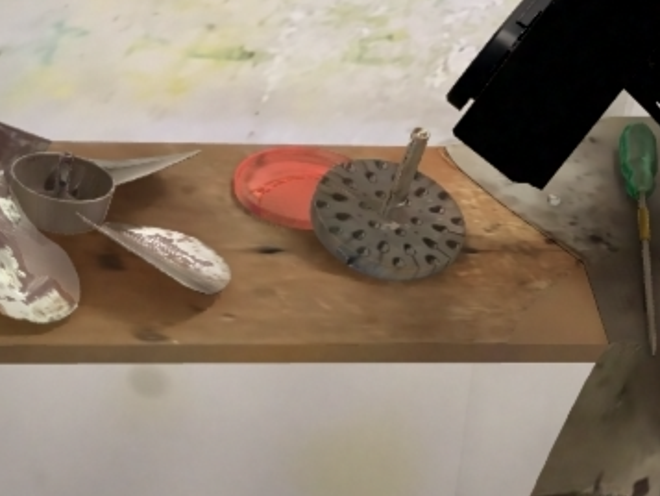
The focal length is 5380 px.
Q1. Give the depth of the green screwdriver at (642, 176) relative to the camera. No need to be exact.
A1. Roughly 4.6m from the viewpoint.

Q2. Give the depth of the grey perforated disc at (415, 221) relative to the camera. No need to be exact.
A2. Roughly 4.5m from the viewpoint.

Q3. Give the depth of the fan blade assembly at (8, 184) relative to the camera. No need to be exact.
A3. Roughly 4.4m from the viewpoint.

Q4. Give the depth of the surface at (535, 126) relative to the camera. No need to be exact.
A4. Roughly 4.1m from the viewpoint.

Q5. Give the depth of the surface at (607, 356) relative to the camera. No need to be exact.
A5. Roughly 4.4m from the viewpoint.

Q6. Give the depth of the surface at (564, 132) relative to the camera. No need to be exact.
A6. Roughly 4.1m from the viewpoint.

